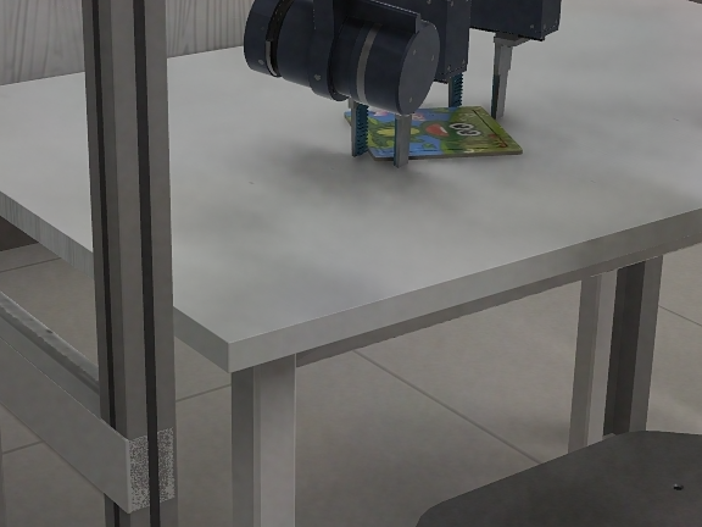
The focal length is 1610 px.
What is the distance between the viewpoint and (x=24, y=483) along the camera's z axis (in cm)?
242.5

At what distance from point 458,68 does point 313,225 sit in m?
0.212

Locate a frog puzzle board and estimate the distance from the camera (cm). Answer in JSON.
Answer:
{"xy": [486, 120], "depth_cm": 166.0}

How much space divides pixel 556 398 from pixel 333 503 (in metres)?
0.511

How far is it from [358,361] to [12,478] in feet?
2.202

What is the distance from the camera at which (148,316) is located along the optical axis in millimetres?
1100

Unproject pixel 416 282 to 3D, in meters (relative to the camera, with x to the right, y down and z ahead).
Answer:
(0.052, 0.015, 1.279)

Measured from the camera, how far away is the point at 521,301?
10.113 ft

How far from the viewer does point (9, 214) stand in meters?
1.448

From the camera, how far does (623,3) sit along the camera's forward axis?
218.1 centimetres

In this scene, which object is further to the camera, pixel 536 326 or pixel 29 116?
pixel 536 326

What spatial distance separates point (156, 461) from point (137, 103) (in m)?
0.265

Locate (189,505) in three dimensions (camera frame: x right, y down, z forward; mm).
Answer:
(-237, 356, 2375)

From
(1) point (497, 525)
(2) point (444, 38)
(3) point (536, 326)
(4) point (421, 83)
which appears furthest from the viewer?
(3) point (536, 326)

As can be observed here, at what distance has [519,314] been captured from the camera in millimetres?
3030

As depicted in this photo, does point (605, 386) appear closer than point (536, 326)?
Yes

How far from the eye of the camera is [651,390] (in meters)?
2.745

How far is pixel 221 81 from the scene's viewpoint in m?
1.793
